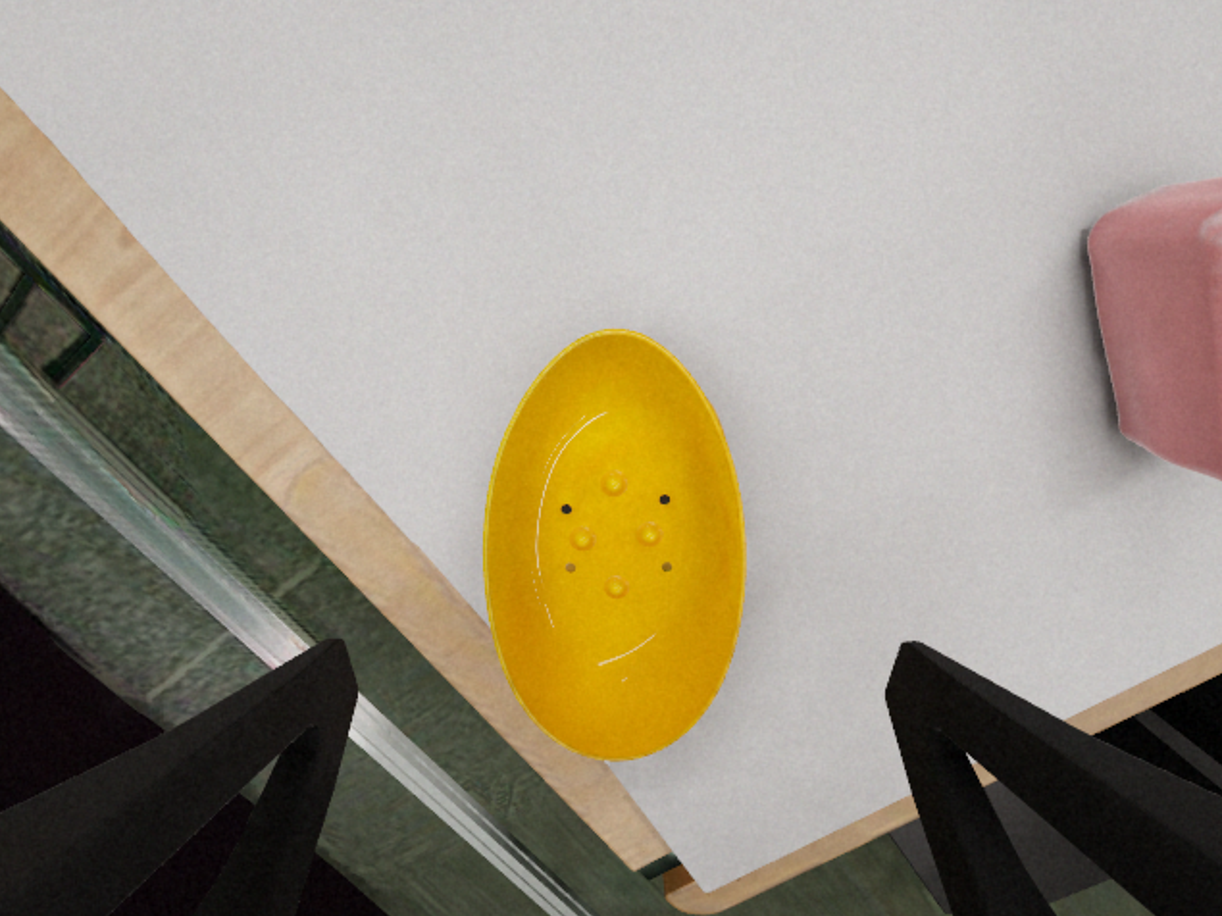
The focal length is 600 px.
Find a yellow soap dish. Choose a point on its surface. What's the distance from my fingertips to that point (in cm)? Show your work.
Where the fingertips would meet: at (621, 668), depth ≈ 11.0 cm
Yellow soap dish: at (634, 605), depth ≈ 20.7 cm
Ahead = object depth − fingertip depth = 20.7 − 11.0 = 9.7 cm
Right of the fingertips ≈ 0.8 cm
Down from the fingertips ≈ 0.3 cm
Straight-line distance = √(ahead² + right² + down²) = √(9.7² + 0.8² + 0.3²) = 9.7 cm
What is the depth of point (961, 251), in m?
0.187
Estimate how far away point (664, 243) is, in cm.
18.7
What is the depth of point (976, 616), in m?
0.234
